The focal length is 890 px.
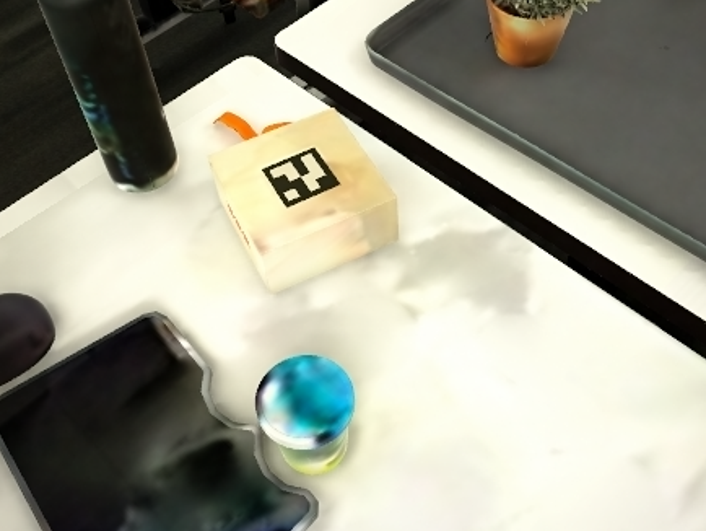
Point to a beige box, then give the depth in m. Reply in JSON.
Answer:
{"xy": [309, 225], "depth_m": 0.759}

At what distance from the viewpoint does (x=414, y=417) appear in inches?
27.99

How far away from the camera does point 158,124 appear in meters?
0.83

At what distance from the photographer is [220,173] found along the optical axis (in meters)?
0.80

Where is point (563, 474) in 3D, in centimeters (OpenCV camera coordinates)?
(16.0, 15.8, 67.5)

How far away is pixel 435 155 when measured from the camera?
88.4 centimetres

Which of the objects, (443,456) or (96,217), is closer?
(443,456)

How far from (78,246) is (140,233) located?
0.06m

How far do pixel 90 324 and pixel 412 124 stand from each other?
1.215 feet

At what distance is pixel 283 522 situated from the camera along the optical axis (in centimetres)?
65.6

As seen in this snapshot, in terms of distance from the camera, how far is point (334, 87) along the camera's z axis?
0.95m

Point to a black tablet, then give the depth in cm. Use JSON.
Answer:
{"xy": [121, 492], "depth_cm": 67.7}

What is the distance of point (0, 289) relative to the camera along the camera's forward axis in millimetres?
815

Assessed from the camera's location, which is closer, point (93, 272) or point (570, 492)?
point (570, 492)

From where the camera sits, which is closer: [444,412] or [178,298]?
[444,412]

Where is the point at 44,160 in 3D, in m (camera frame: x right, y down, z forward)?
(-0.691, -0.235, 1.978)

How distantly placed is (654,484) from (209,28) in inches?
72.17

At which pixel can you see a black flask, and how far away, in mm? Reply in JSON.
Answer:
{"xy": [129, 124], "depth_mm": 802}

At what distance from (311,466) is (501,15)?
0.49 m

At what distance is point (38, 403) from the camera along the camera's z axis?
729 mm

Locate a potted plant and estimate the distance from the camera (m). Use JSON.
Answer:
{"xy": [514, 4], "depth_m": 0.861}
